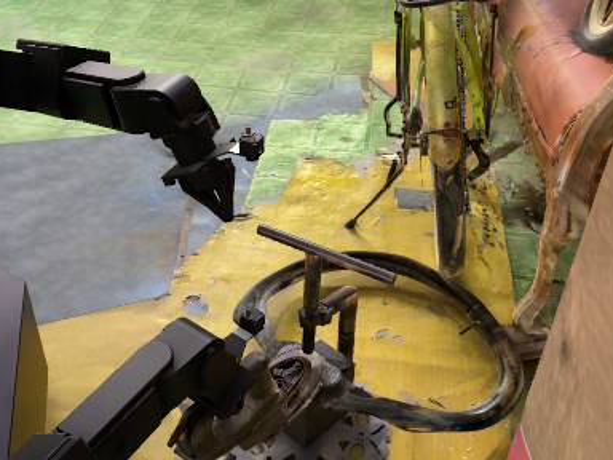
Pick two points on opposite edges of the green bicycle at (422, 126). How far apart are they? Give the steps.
True size ≈ 21.3 cm
Endpoints: (384, 118), (486, 142)
Size in pixels = √((486 − 384)² + (142 − 118)²) = 105 px
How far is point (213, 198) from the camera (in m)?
1.033
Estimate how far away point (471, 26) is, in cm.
154.1
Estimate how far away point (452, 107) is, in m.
1.227
